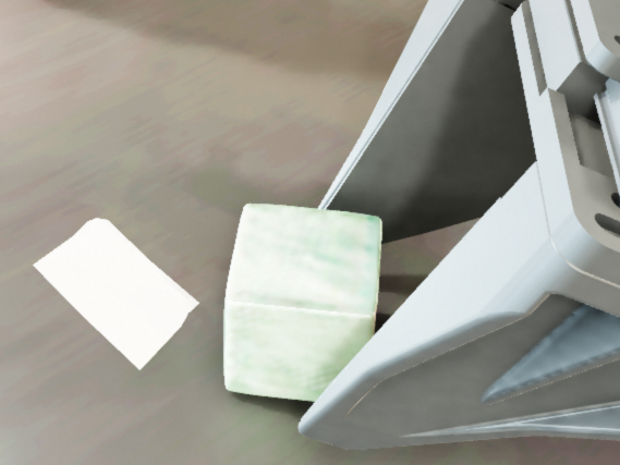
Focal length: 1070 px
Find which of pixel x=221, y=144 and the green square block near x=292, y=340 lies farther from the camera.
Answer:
Pixel x=221, y=144.
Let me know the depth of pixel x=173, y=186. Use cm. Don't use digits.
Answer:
Twenty-seven centimetres.
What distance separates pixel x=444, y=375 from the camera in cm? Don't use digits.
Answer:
Nineteen centimetres.
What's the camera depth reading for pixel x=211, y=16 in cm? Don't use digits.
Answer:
Thirty-three centimetres.
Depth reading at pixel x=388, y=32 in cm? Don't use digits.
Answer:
Thirty-three centimetres.
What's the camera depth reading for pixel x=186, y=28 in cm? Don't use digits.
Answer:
Thirty-three centimetres.
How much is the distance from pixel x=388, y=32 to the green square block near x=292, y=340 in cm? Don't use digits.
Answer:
Fifteen centimetres.
